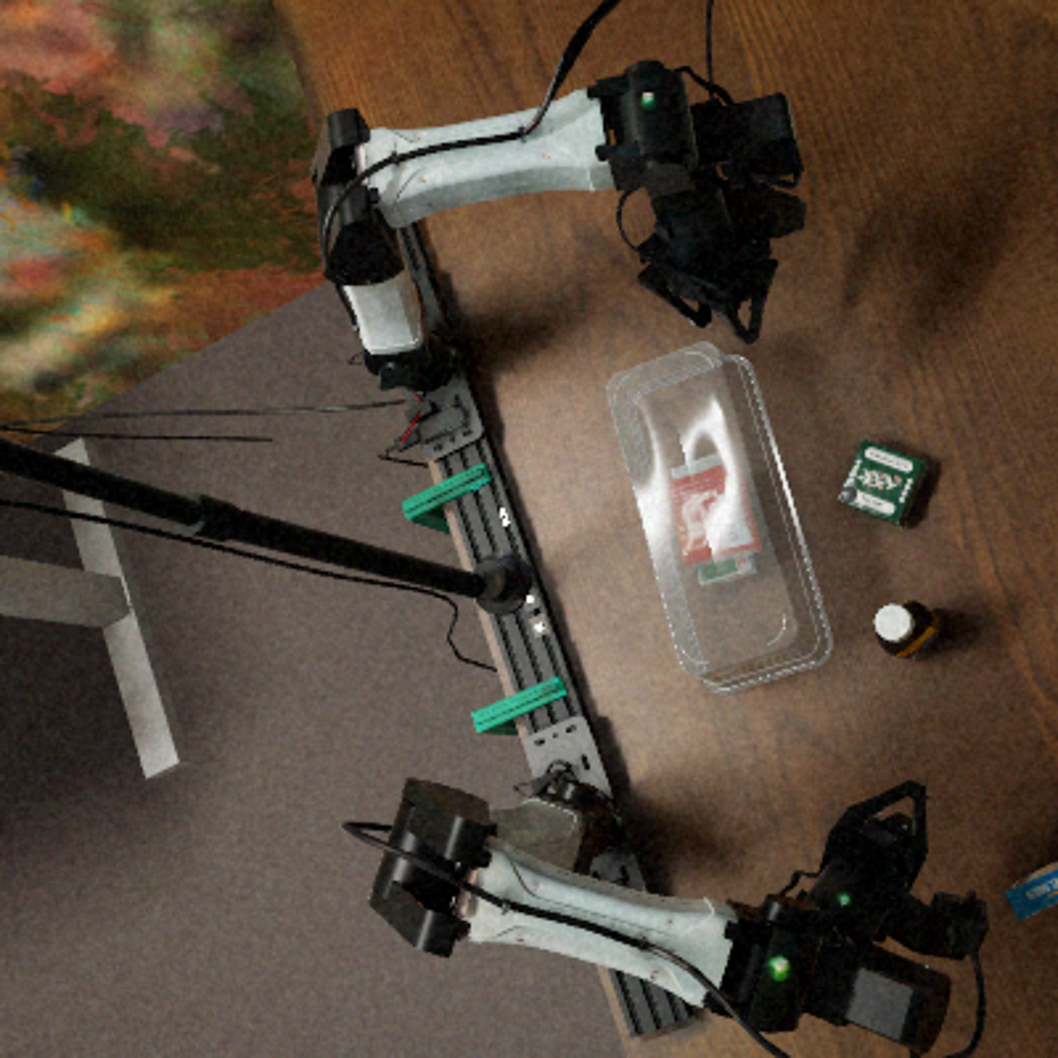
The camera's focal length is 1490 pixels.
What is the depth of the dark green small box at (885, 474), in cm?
136.4
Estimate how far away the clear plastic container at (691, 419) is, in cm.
137.6
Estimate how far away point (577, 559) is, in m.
1.487
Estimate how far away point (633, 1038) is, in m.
1.376
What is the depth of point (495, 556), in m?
1.487
